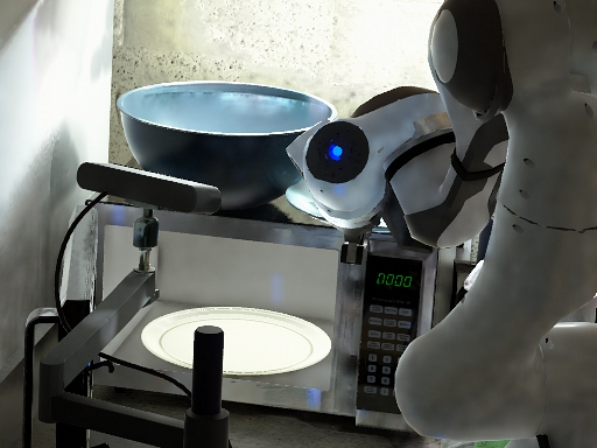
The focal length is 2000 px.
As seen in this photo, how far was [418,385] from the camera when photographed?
1.876 m

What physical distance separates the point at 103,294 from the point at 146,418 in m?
0.820

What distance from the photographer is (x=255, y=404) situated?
269.0 cm

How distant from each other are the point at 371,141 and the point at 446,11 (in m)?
0.352

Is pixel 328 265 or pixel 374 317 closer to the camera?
pixel 374 317

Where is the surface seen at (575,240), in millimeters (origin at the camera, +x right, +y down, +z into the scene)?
(250, 15, 1809)

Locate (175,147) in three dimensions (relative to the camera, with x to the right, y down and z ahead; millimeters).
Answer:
(-157, -97, 2548)

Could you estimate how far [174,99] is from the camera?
2.773 m

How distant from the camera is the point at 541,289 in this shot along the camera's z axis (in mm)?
1830

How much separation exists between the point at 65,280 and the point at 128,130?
319mm

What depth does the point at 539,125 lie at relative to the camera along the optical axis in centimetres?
178.6

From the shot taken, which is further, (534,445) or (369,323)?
(369,323)

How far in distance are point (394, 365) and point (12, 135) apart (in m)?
0.574

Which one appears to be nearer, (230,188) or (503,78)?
(503,78)

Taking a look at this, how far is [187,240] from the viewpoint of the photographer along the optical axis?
2.967m

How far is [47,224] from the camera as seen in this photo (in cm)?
269.4

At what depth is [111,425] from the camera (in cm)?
190.1
